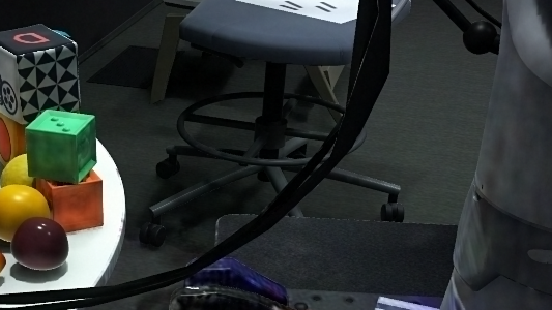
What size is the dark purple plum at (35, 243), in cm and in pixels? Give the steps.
Physical size: about 5.2 cm
Edge pixels: (11, 243), (68, 243)
Size in pixels = 68 - 11 = 57 px
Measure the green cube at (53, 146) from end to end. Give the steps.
Physical size: about 7.5 cm
Edge pixels: (25, 146), (96, 146)
Size in pixels = 96 - 25 = 71 px
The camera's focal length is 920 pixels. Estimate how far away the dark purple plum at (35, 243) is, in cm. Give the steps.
Distance = focal length * physical size / size in pixels = 920 * 5.2 / 57 = 83.9 cm
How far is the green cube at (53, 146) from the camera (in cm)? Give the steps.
Distance = focal length * physical size / size in pixels = 920 * 7.5 / 71 = 97.2 cm
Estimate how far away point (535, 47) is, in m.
0.437
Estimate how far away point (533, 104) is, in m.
0.441
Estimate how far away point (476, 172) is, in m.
0.500
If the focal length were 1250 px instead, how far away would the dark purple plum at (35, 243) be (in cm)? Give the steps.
Distance = focal length * physical size / size in pixels = 1250 * 5.2 / 57 = 114.0 cm
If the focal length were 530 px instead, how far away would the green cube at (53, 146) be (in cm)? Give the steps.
Distance = focal length * physical size / size in pixels = 530 * 7.5 / 71 = 56.0 cm
